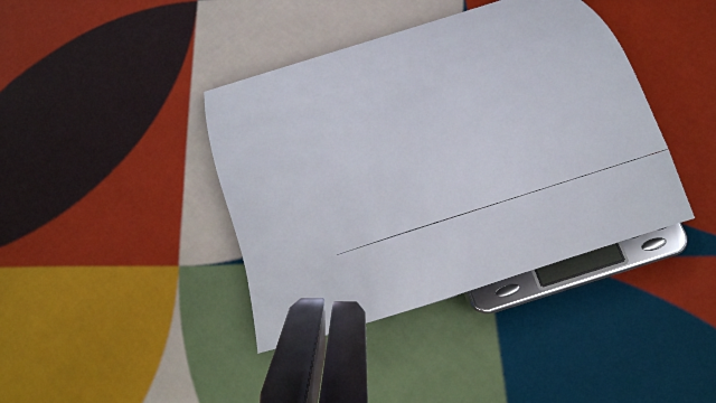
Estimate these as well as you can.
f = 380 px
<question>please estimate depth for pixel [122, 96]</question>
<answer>Roughly 0.230 m.</answer>
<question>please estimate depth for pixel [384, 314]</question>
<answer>Roughly 0.173 m.</answer>
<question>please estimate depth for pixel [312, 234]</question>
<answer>Roughly 0.186 m.</answer>
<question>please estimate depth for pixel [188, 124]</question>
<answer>Roughly 0.223 m.</answer>
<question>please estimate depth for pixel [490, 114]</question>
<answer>Roughly 0.184 m.</answer>
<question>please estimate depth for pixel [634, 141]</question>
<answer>Roughly 0.178 m.</answer>
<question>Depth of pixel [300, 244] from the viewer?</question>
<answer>It's about 0.187 m away.</answer>
